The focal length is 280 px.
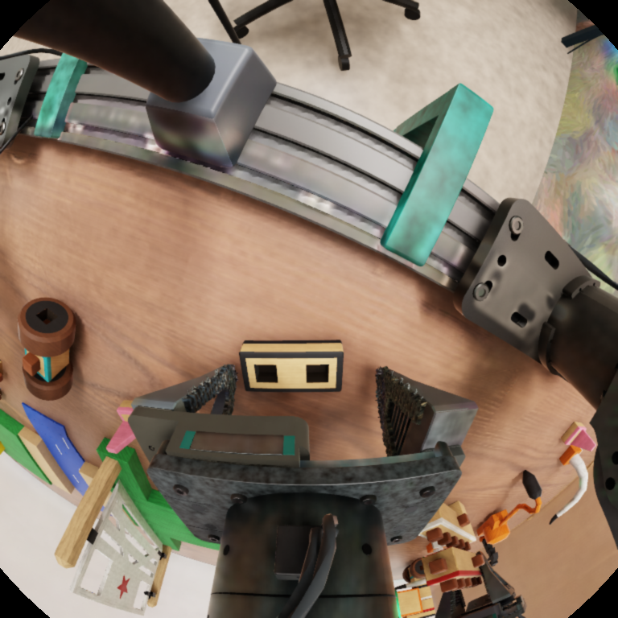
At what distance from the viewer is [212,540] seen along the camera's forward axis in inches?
3.44

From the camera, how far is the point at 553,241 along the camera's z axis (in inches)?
4.22

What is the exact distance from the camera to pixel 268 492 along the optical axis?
69 millimetres

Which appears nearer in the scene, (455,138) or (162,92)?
(162,92)

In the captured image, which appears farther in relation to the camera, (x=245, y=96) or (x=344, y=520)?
(x=245, y=96)

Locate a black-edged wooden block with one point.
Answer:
(257,363)

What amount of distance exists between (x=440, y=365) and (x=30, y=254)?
0.35 metres

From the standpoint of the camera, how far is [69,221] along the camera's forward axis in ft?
0.47

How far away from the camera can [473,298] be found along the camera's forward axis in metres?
0.12

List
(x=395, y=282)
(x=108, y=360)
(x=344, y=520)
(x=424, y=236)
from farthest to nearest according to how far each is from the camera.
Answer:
(x=108, y=360) > (x=395, y=282) > (x=424, y=236) > (x=344, y=520)

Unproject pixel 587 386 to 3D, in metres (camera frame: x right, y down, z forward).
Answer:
(0.149, 0.042, 0.090)

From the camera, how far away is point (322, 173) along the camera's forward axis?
12.0 cm

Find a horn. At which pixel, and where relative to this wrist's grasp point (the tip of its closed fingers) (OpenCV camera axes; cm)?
(567, 457), offset (40.7, 19.1, 8.1)

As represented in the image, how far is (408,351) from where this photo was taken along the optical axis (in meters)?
0.18

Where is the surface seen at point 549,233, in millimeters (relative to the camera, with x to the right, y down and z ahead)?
(129, -40, 106)

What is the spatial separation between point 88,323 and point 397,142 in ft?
0.81

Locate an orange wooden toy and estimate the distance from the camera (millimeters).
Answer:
(496, 524), 298 millimeters

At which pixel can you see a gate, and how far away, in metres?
(119,516), 0.206 metres

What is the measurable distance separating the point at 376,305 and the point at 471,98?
132mm

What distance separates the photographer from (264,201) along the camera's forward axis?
4.95 inches

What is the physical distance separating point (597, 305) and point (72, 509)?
2.980ft
